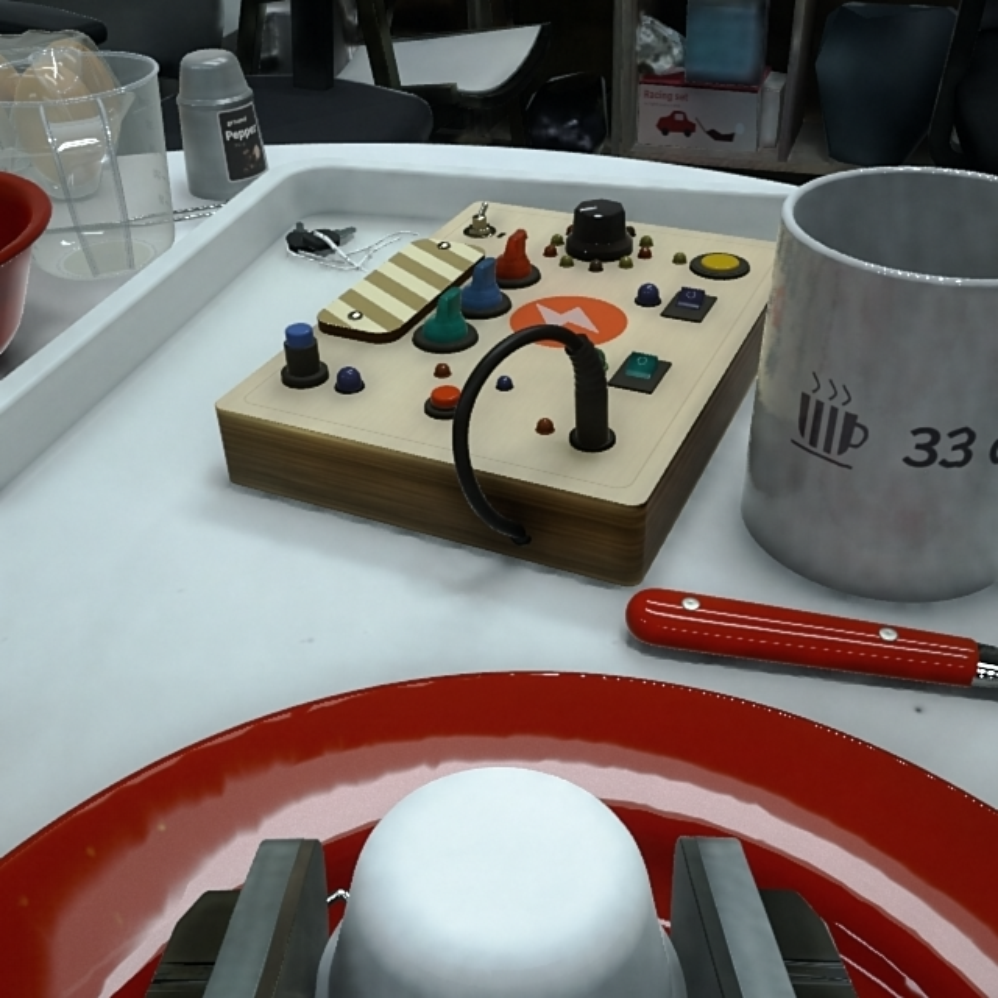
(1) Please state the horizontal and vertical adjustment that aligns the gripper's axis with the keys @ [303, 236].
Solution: Left: 9.1 centimeters; up: 4.2 centimeters
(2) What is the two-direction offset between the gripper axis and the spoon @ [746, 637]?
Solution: Right: 6.4 centimeters; down: 3.7 centimeters
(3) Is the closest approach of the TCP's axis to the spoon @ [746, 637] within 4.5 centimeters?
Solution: No
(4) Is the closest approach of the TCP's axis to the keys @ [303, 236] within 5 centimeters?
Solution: No
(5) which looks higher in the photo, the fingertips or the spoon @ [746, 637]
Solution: The spoon @ [746, 637]
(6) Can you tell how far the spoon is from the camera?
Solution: About 28.9 centimeters
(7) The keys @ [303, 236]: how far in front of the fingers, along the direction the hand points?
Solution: About 42.7 centimeters
